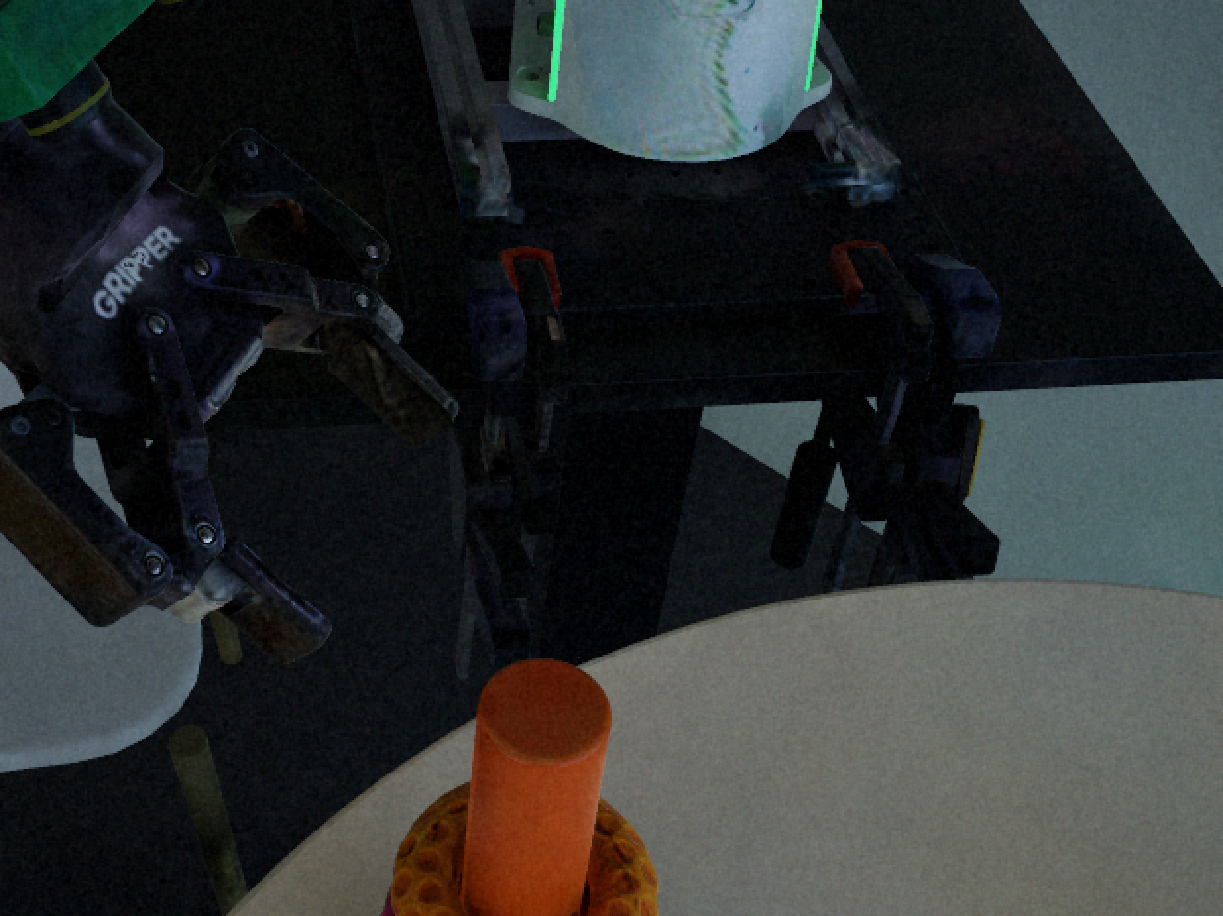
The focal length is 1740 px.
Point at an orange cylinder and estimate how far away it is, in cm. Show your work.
Location: (541, 867)
Opposite edges: (470, 795), (597, 806)
Size in pixels = √((597 − 470)² + (806 − 795)²) = 127 px
True size ≈ 3.9 cm
Depth = focal length × true size / size in pixels = 1740 × 3.9 / 127 = 53.4 cm
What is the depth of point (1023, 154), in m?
1.046
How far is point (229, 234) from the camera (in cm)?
49.5
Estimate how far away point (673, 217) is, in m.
0.958
